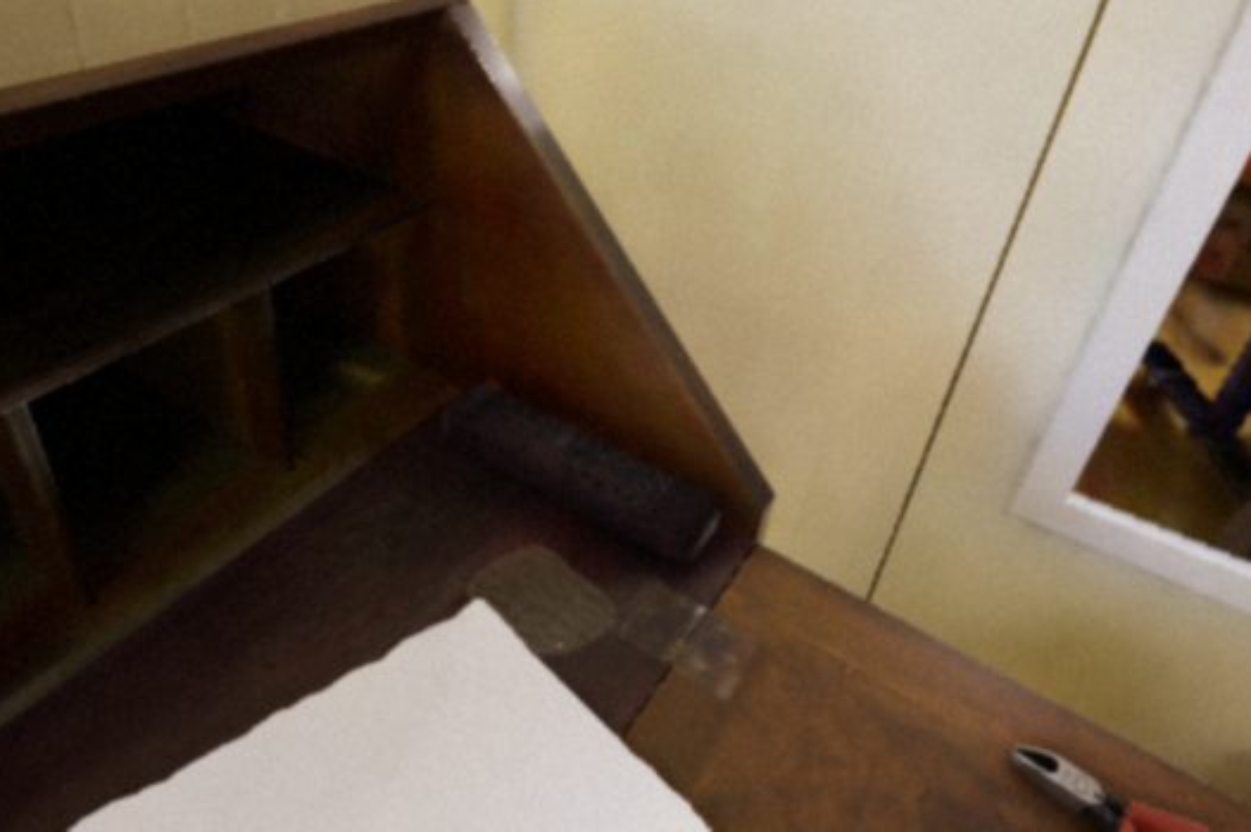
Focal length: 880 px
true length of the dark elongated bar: 179mm
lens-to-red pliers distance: 385mm
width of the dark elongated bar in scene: 45mm
